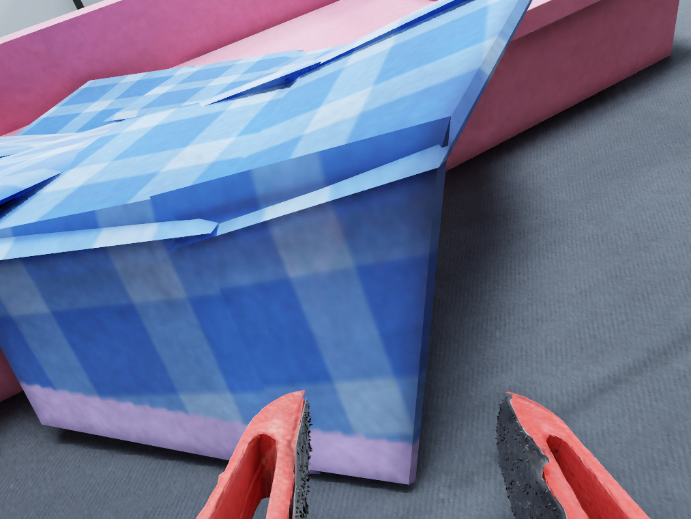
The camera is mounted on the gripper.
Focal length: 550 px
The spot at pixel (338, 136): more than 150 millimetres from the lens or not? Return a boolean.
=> False
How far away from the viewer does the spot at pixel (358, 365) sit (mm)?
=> Around 111 millimetres
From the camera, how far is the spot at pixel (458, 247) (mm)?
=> Around 186 millimetres
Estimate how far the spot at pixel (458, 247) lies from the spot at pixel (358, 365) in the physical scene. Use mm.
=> Around 87 millimetres
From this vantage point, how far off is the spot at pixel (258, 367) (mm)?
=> Around 120 millimetres
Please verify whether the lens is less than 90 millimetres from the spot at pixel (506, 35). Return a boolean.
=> False
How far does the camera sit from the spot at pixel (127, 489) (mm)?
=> Around 143 millimetres
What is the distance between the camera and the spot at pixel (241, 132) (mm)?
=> Around 141 millimetres
